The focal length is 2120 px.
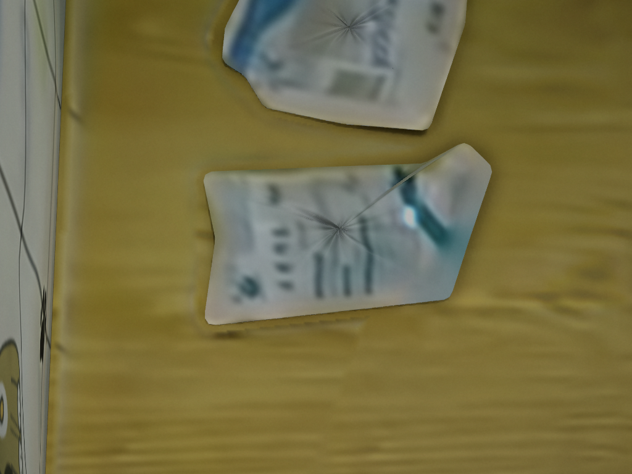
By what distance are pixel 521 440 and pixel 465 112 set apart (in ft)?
0.53

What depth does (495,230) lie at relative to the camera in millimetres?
987

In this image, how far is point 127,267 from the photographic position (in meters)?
0.98

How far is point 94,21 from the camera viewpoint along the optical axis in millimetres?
1023

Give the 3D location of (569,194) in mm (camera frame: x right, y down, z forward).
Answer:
(119, -20, 994)

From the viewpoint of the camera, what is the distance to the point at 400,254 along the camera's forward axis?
3.193 feet

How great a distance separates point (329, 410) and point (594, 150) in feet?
0.59

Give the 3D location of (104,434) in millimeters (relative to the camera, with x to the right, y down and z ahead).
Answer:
(-94, 88, 948)

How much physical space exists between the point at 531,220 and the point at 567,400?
0.291ft

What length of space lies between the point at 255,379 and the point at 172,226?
3.30 inches

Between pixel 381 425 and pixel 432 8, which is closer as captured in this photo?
pixel 381 425

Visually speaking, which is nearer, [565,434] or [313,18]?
[565,434]

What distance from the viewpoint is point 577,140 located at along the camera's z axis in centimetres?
100.4

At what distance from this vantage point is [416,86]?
39.56 inches

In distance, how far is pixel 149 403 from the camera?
3.129ft

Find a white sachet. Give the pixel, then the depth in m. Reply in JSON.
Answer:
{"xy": [358, 236], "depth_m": 0.976}

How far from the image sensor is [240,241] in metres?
0.98

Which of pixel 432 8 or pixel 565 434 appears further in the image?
pixel 432 8
